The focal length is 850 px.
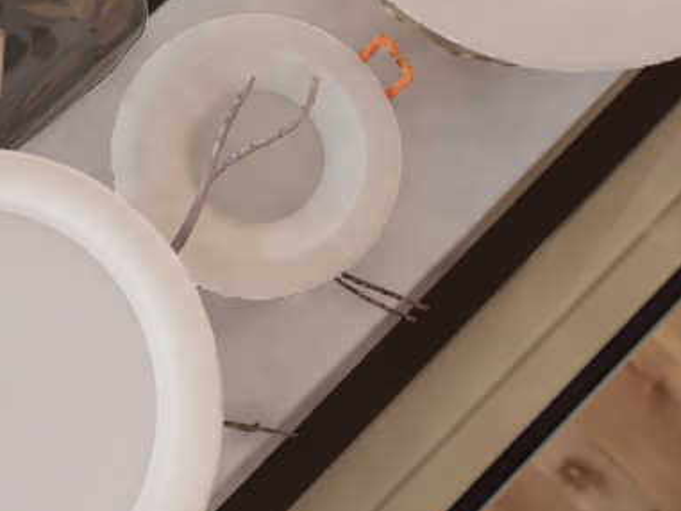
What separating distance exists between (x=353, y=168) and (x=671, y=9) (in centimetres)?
10.8

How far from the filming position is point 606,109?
0.40 m

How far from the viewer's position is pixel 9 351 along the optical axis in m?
0.13

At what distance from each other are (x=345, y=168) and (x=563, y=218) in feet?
0.57

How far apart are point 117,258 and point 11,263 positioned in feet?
0.06

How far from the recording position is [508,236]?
1.302ft

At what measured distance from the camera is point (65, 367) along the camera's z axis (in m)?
0.13

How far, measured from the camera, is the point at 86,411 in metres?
0.13

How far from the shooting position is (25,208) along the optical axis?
13.4 cm

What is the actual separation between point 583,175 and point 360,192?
17.7 centimetres

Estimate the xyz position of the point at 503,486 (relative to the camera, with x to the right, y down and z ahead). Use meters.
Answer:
(0.078, 0.112, 0.432)

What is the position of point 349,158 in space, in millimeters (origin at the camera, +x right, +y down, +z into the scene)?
(3, -31, 272)

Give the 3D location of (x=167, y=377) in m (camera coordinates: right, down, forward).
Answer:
(-0.027, 0.019, 0.130)

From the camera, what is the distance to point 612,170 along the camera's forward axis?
16.49 inches

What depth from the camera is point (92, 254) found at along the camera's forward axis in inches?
5.25

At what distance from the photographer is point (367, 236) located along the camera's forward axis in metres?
0.27
